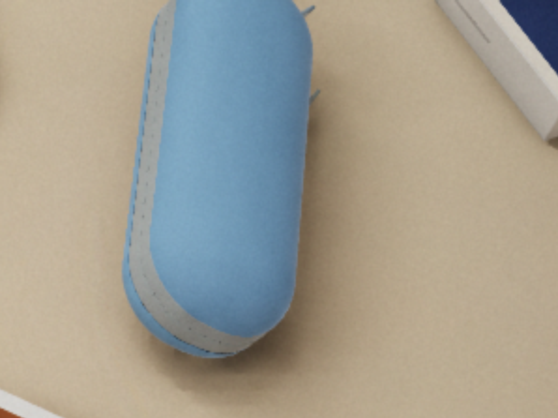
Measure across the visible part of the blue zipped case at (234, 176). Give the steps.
Real size ≈ 7.8 cm
Edge pixels: (134, 165), (303, 185)
Size in the image = √((303 - 134)² + (185 - 165)²) = 170 px
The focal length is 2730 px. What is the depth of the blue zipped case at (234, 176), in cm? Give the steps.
Depth = focal length · real size / size in the image = 2730 · 7.8 / 170 = 125.3 cm
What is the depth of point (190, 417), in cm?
123.7
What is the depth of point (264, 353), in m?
1.263
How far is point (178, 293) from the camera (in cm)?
120.2
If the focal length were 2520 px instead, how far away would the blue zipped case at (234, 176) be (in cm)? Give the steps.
Depth = focal length · real size / size in the image = 2520 · 7.8 / 170 = 115.6 cm
